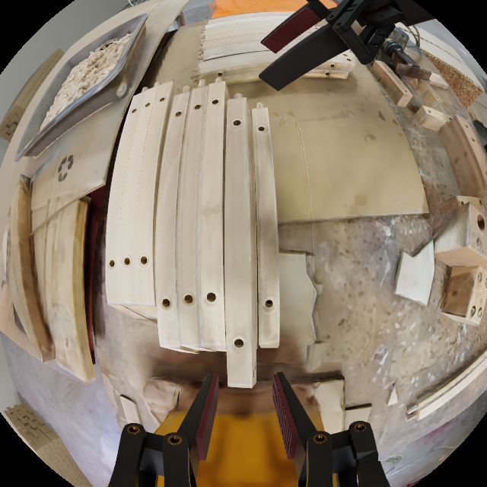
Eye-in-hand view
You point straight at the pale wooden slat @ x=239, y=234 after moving 0.5 cm to the left and 11.7 cm up.
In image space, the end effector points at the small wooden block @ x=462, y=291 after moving up.
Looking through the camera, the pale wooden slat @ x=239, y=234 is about 15.5 cm away.
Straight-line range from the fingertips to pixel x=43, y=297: 31.7 cm.
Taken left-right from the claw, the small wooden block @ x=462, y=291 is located 30.3 cm to the right.
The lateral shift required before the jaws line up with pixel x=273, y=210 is 2.8 cm to the right.
